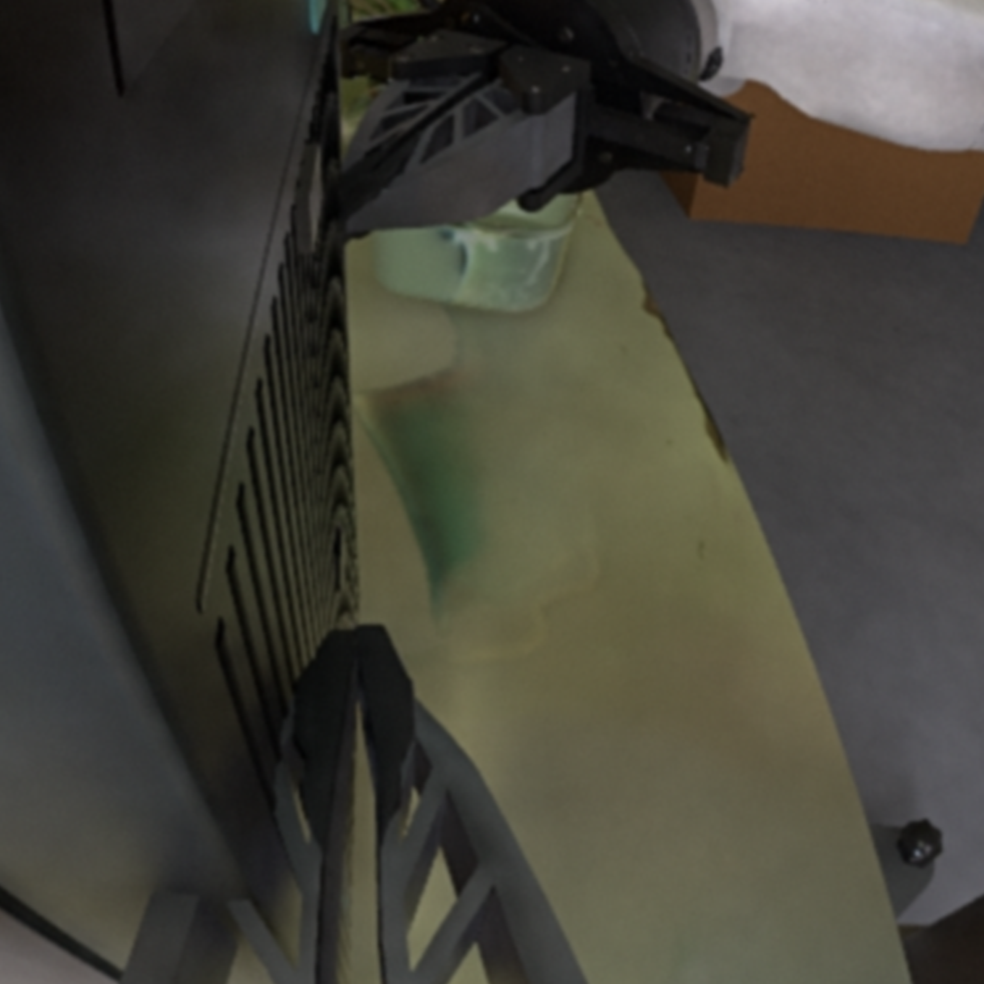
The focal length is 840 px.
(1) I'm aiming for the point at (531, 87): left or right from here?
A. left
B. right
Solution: B
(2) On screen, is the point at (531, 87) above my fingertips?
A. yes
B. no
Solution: A
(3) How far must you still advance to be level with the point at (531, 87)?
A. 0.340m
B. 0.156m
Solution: B
